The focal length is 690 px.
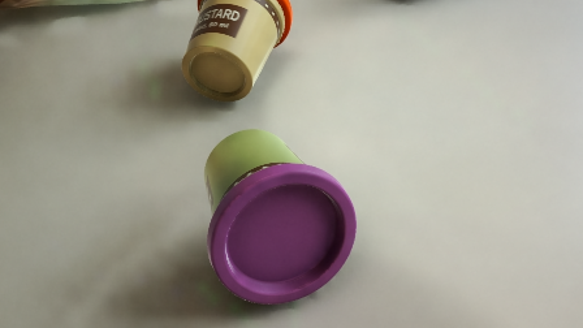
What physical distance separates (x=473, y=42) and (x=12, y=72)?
26.7 centimetres

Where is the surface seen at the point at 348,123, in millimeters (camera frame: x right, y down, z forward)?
(27, -20, 331)

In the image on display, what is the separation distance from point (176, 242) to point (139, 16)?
0.22m

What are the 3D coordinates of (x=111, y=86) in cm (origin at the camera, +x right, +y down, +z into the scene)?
(-10.0, -4.3, 38.8)

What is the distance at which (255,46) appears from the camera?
0.34m

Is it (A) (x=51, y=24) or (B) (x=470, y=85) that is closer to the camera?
(B) (x=470, y=85)

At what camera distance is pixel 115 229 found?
0.30 meters

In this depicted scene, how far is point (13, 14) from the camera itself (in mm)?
482

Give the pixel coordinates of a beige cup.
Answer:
(225, 64)

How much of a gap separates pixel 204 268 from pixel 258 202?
0.172 feet

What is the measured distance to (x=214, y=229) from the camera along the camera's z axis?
226mm

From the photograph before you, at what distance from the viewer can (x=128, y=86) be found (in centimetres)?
38.6

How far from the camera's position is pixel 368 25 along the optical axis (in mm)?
403

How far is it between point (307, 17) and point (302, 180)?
0.704ft

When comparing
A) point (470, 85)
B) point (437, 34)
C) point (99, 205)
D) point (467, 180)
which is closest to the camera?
point (467, 180)

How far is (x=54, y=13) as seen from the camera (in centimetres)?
47.4

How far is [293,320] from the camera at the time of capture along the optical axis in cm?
24.5

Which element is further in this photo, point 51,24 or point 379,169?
point 51,24
